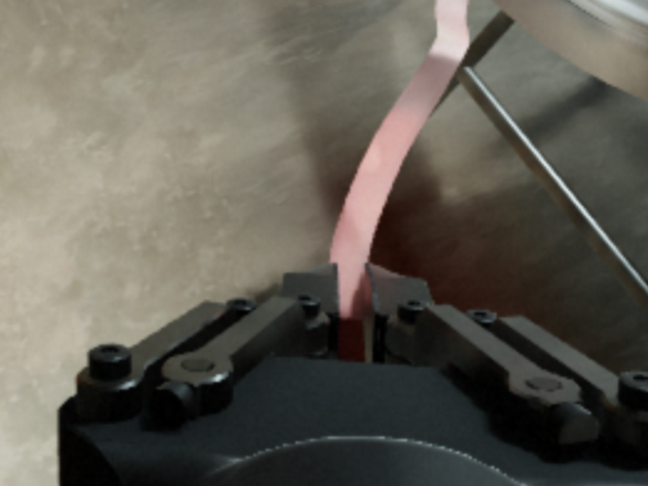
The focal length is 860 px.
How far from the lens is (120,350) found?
0.13m

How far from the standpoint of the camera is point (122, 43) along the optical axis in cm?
141.9

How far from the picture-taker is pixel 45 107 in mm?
1347

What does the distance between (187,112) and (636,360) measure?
74.0cm

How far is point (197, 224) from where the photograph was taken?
1247mm

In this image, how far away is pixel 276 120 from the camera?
1.34m

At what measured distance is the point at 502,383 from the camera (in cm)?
13.8

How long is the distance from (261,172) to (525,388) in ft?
3.86

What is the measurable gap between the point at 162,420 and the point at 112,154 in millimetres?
1229

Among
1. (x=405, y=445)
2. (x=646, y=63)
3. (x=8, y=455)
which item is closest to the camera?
(x=405, y=445)

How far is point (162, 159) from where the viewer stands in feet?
4.27

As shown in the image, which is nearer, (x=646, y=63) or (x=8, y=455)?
(x=646, y=63)

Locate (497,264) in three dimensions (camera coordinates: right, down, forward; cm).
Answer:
(24.1, 2.8, 122.8)

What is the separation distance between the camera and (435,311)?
0.16 meters

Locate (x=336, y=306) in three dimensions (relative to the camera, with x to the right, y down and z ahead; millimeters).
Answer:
(2, 13, 186)

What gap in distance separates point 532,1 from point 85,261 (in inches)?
36.67

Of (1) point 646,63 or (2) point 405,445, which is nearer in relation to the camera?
(2) point 405,445
